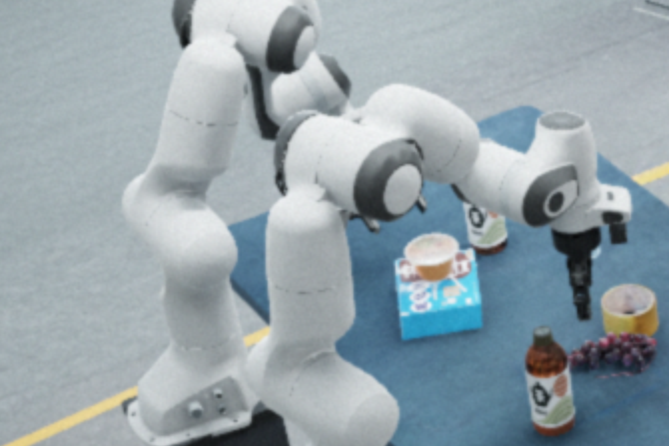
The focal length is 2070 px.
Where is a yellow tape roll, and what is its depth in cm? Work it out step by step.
Position in the image: (614, 315)
Edge pixels: (603, 311), (656, 308)
Size in the image = sqrt((656 - 603)^2 + (311 - 308)^2) = 53 px
Real size ≈ 8.8 cm
Depth = focal length * real size / size in the image = 2070 * 8.8 / 53 = 343.7 cm
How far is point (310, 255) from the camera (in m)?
2.642
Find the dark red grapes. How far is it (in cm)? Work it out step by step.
Position in the image: (598, 349)
Edge pixels: (571, 351), (656, 353)
Size in the image = sqrt((656 - 571)^2 + (353 - 351)^2) = 85 px
Real size ≈ 14.0 cm
Depth = focal length * real size / size in the image = 2070 * 14.0 / 85 = 340.9 cm
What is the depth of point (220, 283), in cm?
315.5
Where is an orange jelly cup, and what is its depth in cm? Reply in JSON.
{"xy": [426, 249], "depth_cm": 349.3}
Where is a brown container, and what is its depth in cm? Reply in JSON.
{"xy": [552, 379], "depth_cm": 317.3}
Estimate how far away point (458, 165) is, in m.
2.790
